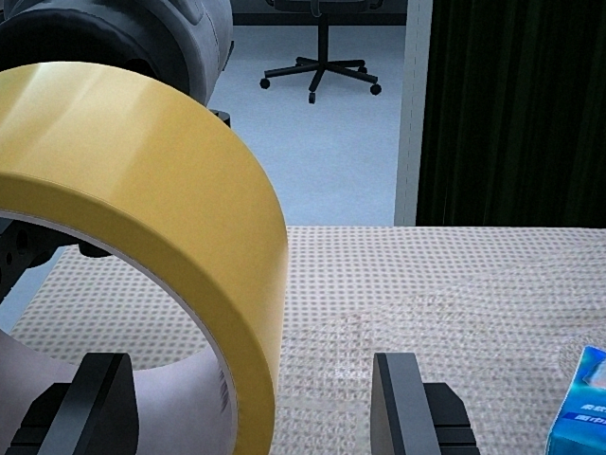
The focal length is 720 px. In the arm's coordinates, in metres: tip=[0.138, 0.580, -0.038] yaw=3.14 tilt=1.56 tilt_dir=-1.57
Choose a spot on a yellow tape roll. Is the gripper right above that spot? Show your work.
Yellow tape roll: pixel (187, 192)
Where the gripper would land: below the picture
Offset right in the picture ≈ -0.009 m
Offset up in the picture ≈ 0.007 m
Picture right, in the arm's axes = (cos(yaw), sin(yaw)) = (cos(3.14), sin(3.14)) = (-1.000, 0.002)
Picture up, in the arm's axes = (-sin(yaw), cos(yaw)) = (-0.002, -1.000)
Move = offset right × picture right + offset up × picture up = -0.009 × (-1.000, 0.002) + 0.007 × (-0.002, -1.000) = (0.009, -0.007) m
New position = tip + move = (0.138, 0.580) + (0.009, -0.007) = (0.147, 0.573) m
Length of the move = √(0.009² + (-0.007)²) = 0.011 m
Lined up (within 0.02 m)? 0.011 < 0.02, so yes
